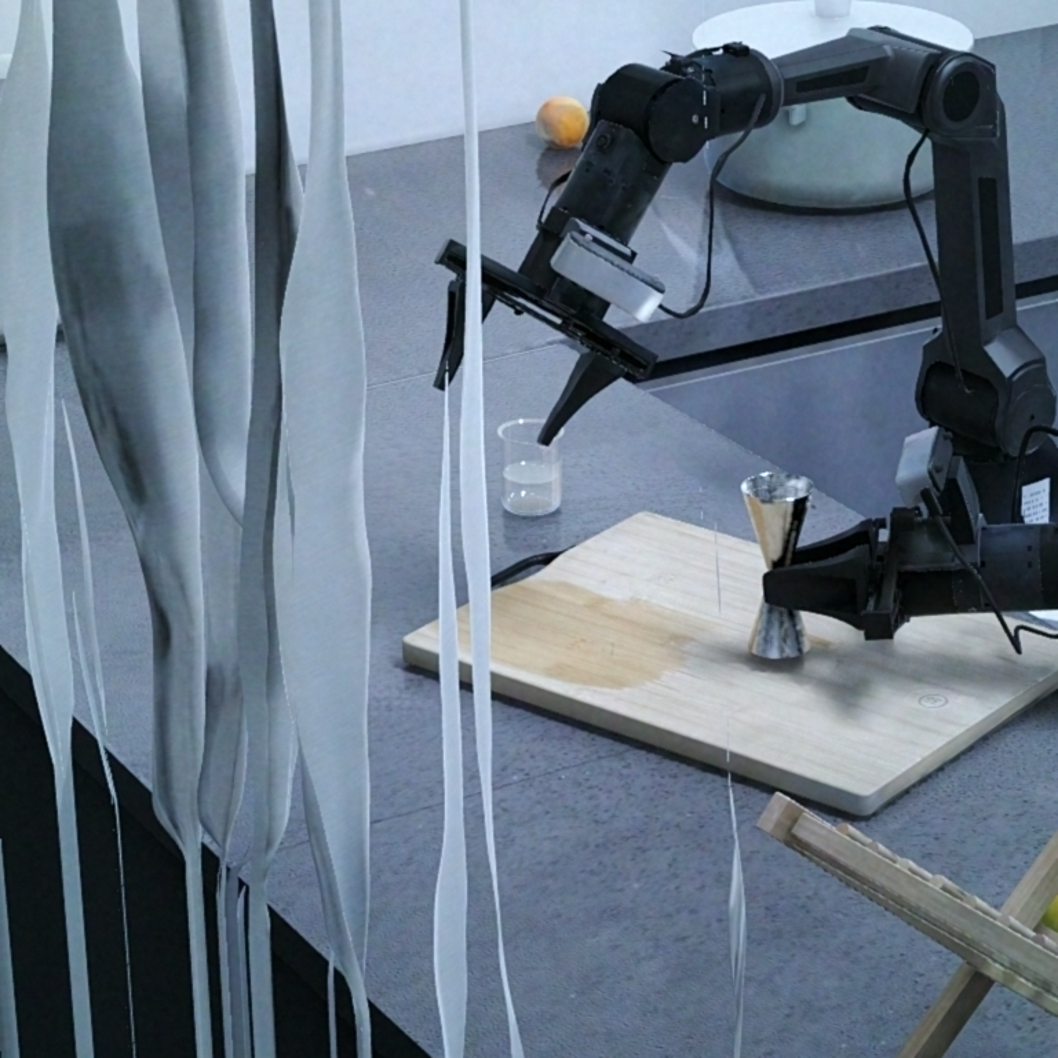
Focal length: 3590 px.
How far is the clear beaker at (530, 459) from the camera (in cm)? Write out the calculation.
Real size: about 7.3 cm
Opposite edges: (530, 418), (530, 514)
Apparent size = 514 - 418 = 96 px
Depth = focal length * real size / apparent size = 3590 * 7.3 / 96 = 273.0 cm
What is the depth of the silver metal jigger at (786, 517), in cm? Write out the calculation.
Real size: about 5.2 cm
Opposite edges: (773, 472), (796, 547)
Apparent size = sqrt((796 - 773)^2 + (547 - 472)^2) = 78 px
Depth = focal length * real size / apparent size = 3590 * 5.2 / 78 = 239.3 cm
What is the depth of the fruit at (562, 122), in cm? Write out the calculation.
Real size: about 5.0 cm
Opposite edges: (562, 96), (562, 148)
Apparent size = 148 - 96 = 52 px
Depth = focal length * real size / apparent size = 3590 * 5.0 / 52 = 345.2 cm
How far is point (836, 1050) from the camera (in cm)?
195.4
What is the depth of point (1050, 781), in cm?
224.0
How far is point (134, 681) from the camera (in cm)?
239.5
